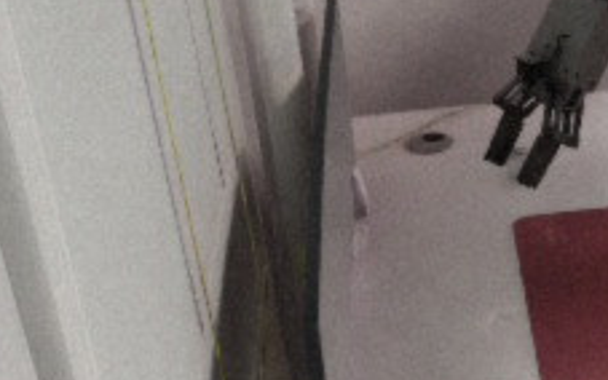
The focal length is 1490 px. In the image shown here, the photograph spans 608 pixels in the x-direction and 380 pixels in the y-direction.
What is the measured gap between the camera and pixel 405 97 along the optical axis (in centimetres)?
225.6

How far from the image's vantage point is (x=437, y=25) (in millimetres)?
2206

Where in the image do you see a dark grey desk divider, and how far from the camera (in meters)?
(322,196), 1.361 meters

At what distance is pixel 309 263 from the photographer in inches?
48.99

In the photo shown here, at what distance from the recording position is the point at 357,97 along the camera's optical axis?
225.8cm

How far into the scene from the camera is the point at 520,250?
1732 mm

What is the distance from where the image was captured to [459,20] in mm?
2202

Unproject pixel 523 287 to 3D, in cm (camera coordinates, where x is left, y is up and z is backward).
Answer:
(-24.5, -10.9, -165.5)

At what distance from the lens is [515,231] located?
5.825 feet

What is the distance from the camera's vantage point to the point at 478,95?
2.251 metres
